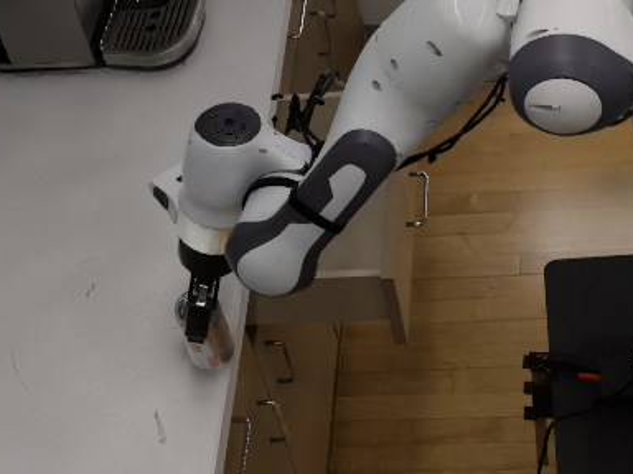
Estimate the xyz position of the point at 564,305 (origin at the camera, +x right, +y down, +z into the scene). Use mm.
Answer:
(342, 94, 1930)

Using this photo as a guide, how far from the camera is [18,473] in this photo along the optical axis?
5.756ft

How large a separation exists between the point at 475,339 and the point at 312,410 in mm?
483

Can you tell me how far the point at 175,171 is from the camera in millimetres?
1634

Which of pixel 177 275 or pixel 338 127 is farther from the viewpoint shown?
pixel 177 275

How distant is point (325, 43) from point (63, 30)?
74.0cm

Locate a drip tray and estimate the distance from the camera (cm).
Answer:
[170, 38], 220.0 cm

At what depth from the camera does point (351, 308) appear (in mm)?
2015

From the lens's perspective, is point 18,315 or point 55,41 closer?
point 18,315

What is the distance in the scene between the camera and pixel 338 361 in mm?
2847

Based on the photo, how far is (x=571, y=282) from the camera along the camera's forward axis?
1.953 m

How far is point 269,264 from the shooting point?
144.7 centimetres

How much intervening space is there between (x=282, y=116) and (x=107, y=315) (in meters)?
0.512

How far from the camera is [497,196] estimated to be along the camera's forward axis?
3.062 m

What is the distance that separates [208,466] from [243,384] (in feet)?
0.940

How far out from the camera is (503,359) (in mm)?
2779

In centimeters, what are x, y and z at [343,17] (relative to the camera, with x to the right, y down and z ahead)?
(5.8, -47.2, 301.3)

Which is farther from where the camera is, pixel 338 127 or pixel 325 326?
pixel 325 326
